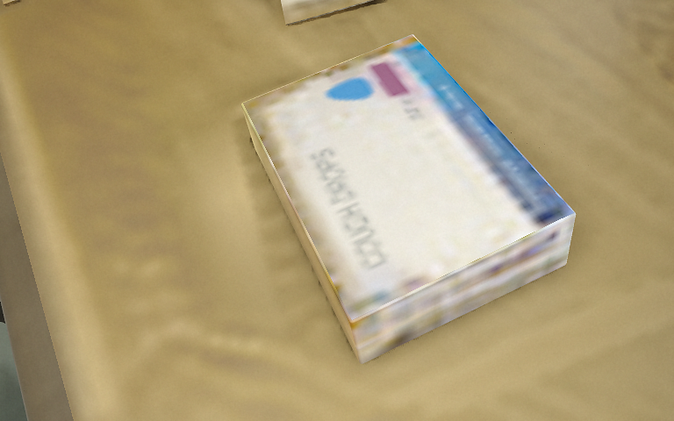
Operator: What distance separates the spot at pixel 425,58 from the camera?
Robot: 10.4 inches
Operator: From the spot at pixel 476,177, how far is the spot at pixel 417,124?
Robot: 1.2 inches
Operator: Could you estimate how far the spot at pixel 417,124 is from the camera?
Robot: 9.6 inches
Operator: So how far away from us is the spot at pixel 340,169 in this picture?
Robot: 9.3 inches
Operator: Camera distance of the spot at pixel 306,126?
Robot: 9.9 inches
Operator: How far away from the viewer does the spot at pixel 434,141 sit?
Robot: 9.4 inches
